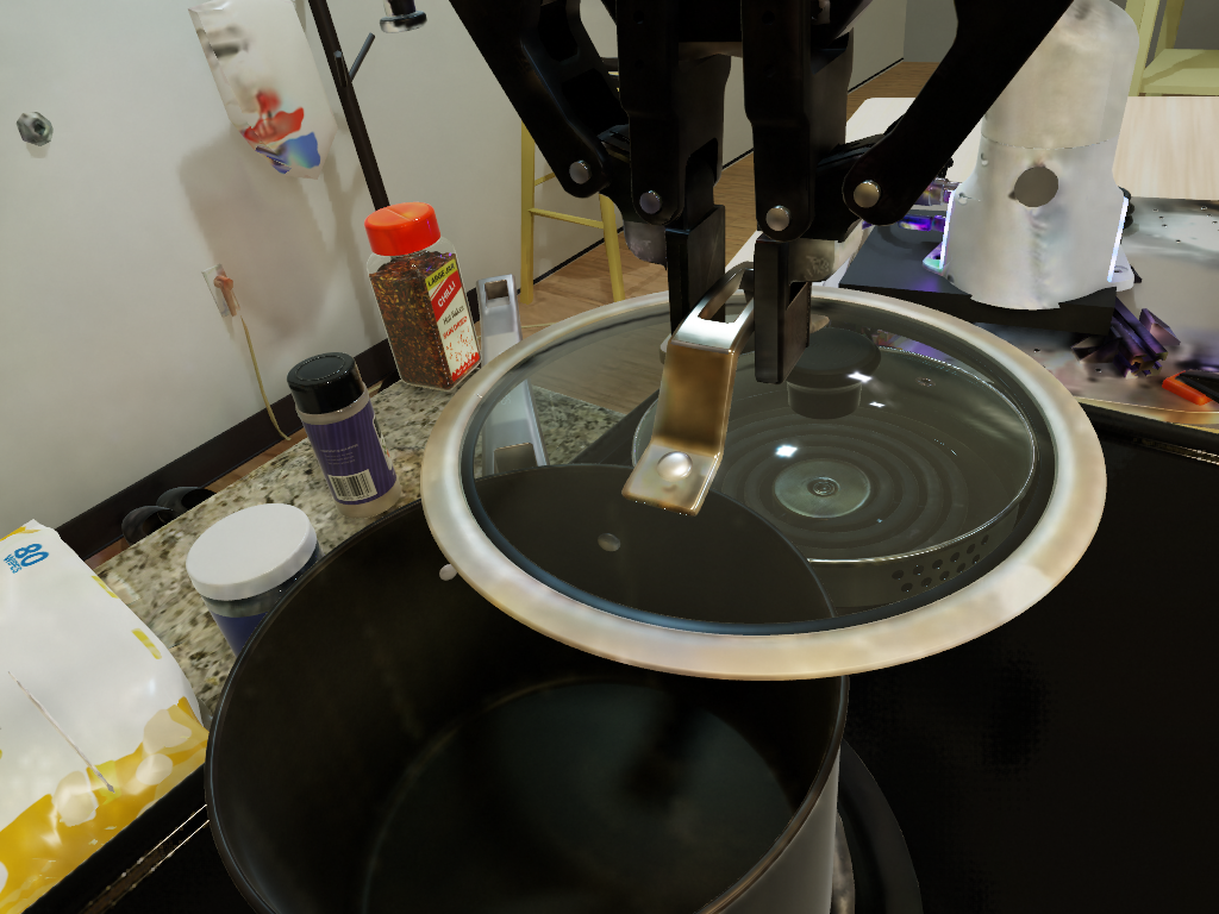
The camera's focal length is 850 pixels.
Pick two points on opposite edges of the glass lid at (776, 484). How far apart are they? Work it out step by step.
Physical span: about 16.9 cm
Endpoints: (448, 402), (1078, 561)
Span in the image = sqrt((1078 - 448)^2 + (561 - 402)^2) = 650 px
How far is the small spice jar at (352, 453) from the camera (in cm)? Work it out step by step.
Physical span: about 4.5 cm
Endpoints: (320, 465), (385, 442)
Span in the image = sqrt((385 - 320)^2 + (465 - 442)^2) = 69 px
Distance = focal length * physical span / span in the image = 850 * 4.5 / 69 = 55.4 cm
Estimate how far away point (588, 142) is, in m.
0.19
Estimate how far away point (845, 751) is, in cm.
33.5
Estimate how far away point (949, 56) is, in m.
0.15
